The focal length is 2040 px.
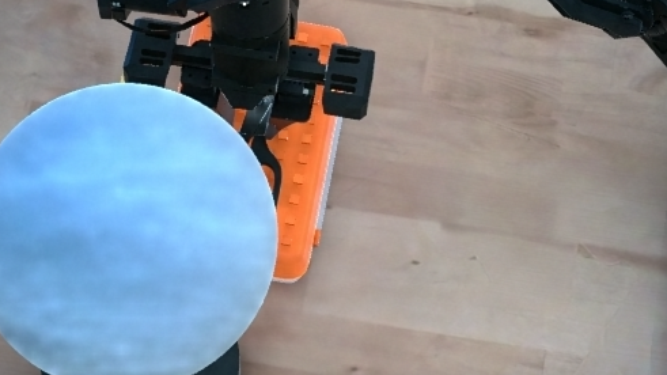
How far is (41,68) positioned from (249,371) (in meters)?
0.312

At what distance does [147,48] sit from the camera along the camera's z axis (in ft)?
4.889

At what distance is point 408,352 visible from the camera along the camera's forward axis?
5.253 ft

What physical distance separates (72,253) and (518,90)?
0.578 meters

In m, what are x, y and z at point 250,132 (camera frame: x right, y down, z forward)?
(-0.063, -0.042, 1.565)

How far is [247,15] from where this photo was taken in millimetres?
1402

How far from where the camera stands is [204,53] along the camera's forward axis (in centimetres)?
149.3

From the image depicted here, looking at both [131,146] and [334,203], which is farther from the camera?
[334,203]

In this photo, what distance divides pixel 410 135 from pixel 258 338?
21.4cm

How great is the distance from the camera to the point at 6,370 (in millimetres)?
1587

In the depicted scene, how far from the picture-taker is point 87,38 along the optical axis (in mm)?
1695

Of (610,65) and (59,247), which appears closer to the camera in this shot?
(59,247)

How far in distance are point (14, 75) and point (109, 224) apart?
50.1 centimetres

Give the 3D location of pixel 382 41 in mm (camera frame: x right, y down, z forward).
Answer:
(41, -122, 1702)

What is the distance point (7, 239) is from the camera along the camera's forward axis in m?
1.234

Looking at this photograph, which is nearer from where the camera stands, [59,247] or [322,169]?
[59,247]

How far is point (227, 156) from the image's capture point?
1259mm

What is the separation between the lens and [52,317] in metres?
1.230

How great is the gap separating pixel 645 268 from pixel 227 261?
1.651 feet

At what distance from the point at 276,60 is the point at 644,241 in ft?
1.237

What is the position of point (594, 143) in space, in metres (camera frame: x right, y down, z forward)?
(0.213, -0.036, 1.672)
